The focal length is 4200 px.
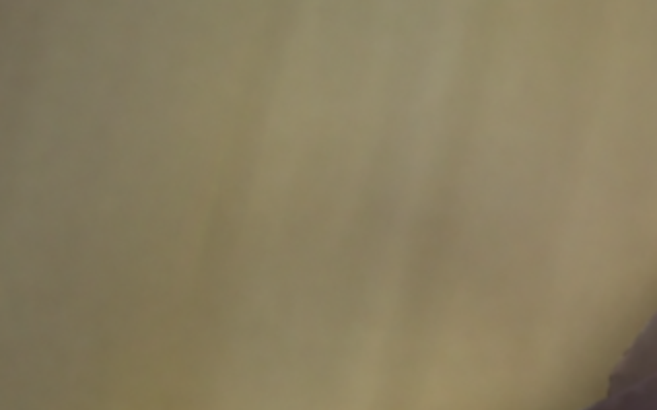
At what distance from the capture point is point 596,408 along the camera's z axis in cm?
64.0

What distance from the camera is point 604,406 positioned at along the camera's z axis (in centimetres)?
64.0

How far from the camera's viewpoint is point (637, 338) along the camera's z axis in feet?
2.118

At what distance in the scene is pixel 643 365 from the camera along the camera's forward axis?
25.33 inches

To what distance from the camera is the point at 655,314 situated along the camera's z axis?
0.647 meters

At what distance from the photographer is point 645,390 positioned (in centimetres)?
64.1
